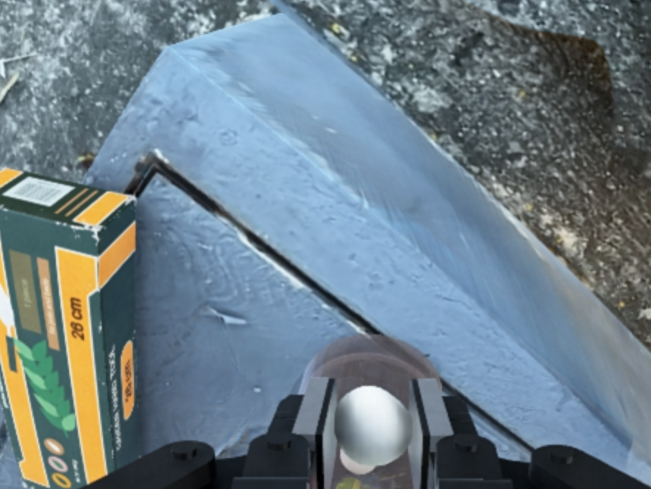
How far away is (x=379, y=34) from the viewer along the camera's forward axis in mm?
579

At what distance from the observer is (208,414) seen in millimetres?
437

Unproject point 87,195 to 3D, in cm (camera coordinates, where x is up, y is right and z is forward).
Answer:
(3.1, -14.5, 33.3)

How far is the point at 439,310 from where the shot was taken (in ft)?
1.198

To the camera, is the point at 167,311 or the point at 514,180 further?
the point at 514,180

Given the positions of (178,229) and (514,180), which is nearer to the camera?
(178,229)

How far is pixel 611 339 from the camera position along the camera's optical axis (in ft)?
1.881

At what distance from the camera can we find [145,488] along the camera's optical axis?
0.302ft

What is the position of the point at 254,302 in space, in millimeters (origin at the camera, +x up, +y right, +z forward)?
(-38, -48, 384)

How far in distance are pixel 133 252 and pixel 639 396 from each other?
472 millimetres

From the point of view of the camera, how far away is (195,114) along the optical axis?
332mm

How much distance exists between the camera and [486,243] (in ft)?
1.549

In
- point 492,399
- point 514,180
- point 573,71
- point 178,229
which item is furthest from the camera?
point 514,180

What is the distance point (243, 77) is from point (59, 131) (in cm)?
42.6

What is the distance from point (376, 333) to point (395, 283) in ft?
0.137

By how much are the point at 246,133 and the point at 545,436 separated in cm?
30.6

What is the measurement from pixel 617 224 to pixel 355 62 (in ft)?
1.174

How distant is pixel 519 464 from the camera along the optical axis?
0.352ft

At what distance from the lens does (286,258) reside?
36.6 centimetres

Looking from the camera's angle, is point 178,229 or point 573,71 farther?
point 573,71

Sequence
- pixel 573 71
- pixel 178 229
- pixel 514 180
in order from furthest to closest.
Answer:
pixel 514 180, pixel 573 71, pixel 178 229

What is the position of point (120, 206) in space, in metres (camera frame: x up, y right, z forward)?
(0.023, -0.121, 0.328)

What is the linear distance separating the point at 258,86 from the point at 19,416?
30.3 cm
